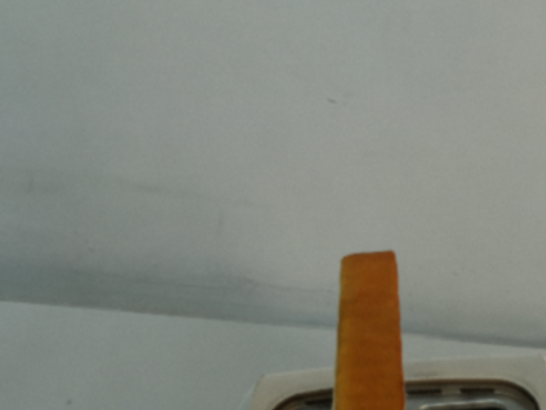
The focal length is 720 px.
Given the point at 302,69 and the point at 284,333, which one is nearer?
the point at 302,69

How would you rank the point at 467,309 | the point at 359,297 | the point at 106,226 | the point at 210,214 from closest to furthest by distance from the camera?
1. the point at 359,297
2. the point at 467,309
3. the point at 210,214
4. the point at 106,226

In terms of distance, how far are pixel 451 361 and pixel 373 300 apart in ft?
0.267

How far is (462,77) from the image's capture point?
39.5 centimetres

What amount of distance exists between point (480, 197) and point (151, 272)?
0.275 metres

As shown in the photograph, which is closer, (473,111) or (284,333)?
(473,111)

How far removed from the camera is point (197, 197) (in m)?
0.521

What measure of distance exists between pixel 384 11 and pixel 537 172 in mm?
130

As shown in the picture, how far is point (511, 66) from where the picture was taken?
381 mm

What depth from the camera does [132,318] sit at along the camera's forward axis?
0.591m

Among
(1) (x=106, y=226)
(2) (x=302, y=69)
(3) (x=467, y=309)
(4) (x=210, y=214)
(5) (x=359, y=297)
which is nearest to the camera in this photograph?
(5) (x=359, y=297)

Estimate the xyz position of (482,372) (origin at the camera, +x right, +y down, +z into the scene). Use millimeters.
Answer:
(73, 58, 247)

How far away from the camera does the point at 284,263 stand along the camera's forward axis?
0.525m

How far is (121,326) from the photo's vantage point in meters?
0.586

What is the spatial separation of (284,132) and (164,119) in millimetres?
86

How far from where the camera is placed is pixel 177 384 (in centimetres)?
51.6

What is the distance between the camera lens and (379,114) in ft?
1.405

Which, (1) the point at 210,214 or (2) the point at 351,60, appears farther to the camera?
(1) the point at 210,214

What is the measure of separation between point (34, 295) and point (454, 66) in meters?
0.433

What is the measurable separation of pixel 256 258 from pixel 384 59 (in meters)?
0.191

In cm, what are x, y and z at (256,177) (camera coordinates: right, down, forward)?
(-1.1, -1.9, 49.0)

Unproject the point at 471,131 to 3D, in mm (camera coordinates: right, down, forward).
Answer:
(116, -43, 411)

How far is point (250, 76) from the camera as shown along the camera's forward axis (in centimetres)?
44.8
